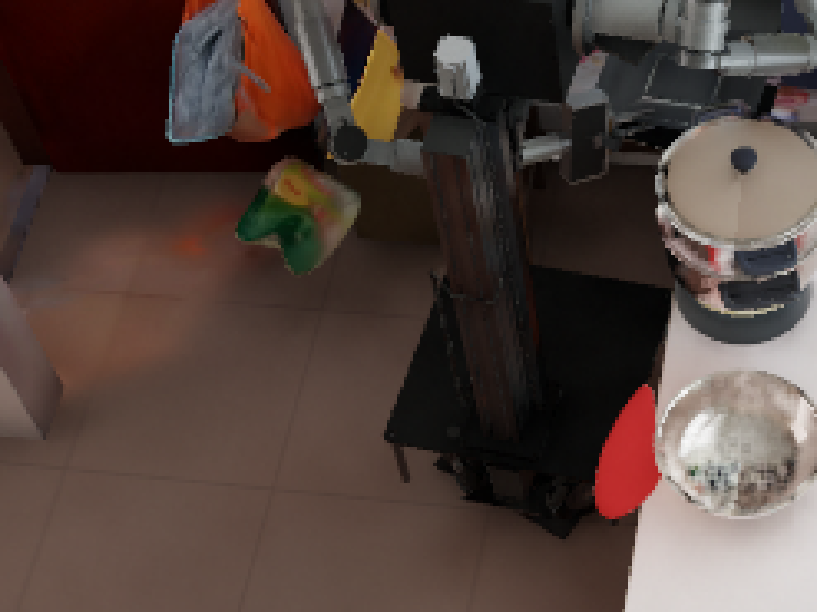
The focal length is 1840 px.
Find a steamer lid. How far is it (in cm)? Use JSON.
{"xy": [749, 157], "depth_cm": 304.8}
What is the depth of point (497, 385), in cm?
357.9
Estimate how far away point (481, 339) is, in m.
3.452
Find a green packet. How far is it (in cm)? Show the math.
Position in the image: (289, 193)
Edges: (280, 247), (325, 175)
Apparent size = sqrt((325 - 280)^2 + (247 - 175)^2) = 85 px
Actual size: about 19.5 cm
Distance from the camera = focal length * actual size / apparent size = 1840 * 19.5 / 85 = 422.1 cm
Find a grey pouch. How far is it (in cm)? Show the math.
Position in the image: (203, 34)
Edges: (191, 20), (225, 131)
Apparent size = sqrt((225 - 191)^2 + (131 - 20)^2) = 116 px
Actual size: about 24.3 cm
Distance from the camera = focal length * actual size / apparent size = 1840 * 24.3 / 116 = 385.4 cm
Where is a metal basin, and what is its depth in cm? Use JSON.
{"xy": [759, 441], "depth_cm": 320.3}
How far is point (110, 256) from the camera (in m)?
4.542
